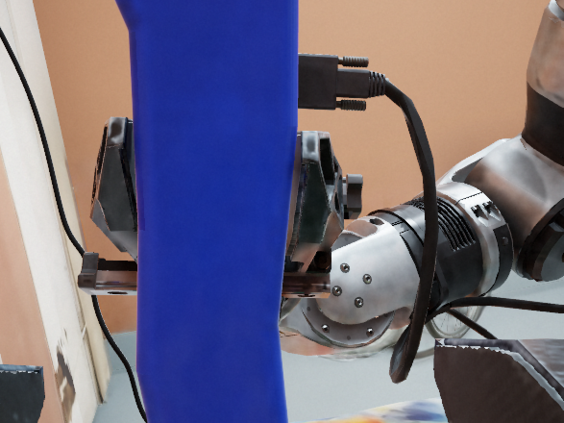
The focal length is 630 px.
How far would my fingertips travel in a straight line to get to the spot at 431,306? (Unit: cm) -> 24.0
How far would my fingertips travel in a straight line to get to the spot at 169,146? (Unit: cm) -> 4.9
How far would my fingertips travel in a straight line to get to the spot at 149,65? (Unit: cm) -> 6.3
